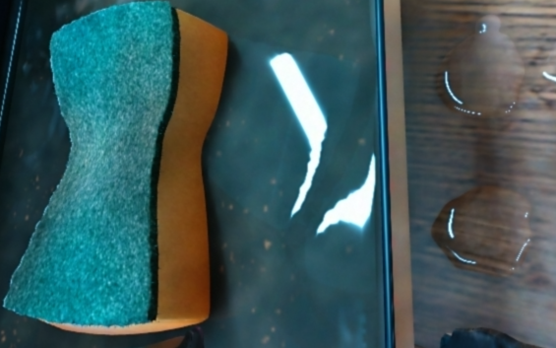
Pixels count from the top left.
Prompt: From the camera, how far is the surface at (369, 8)?
a. 13.1 cm b. 6.4 cm
Response: a

Prompt: What's farther from the viewpoint: the surface at (126, 133) or the surface at (467, 75)?
a. the surface at (467, 75) b. the surface at (126, 133)
Response: b

Prompt: Tell which is farther away: the surface at (41, 34) or the surface at (308, 41).
a. the surface at (308, 41) b. the surface at (41, 34)
Response: b

Prompt: The surface at (451, 137) is how far from the camera?
a. 26.0 cm b. 12.1 cm
Response: b

